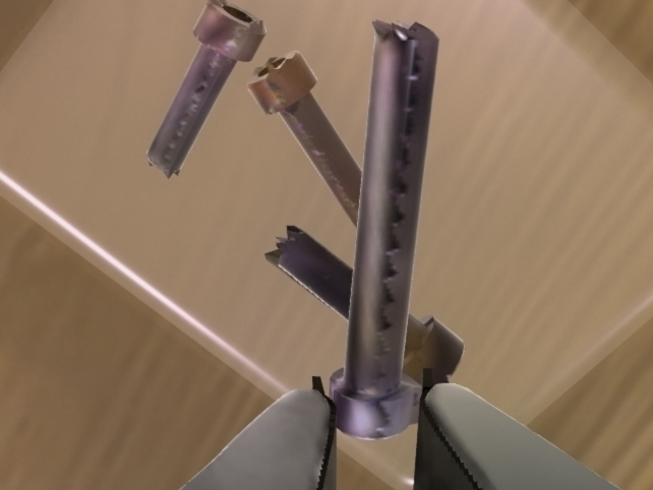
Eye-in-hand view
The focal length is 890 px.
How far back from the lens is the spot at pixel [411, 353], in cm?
Approx. 13.7 cm

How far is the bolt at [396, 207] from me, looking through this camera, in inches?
Approx. 2.8 in

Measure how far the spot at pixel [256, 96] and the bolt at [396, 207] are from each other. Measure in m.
Approx. 0.056 m

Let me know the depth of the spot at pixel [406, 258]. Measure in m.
Approx. 0.074 m

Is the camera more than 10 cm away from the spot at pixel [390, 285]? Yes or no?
No

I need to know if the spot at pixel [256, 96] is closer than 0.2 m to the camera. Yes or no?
Yes

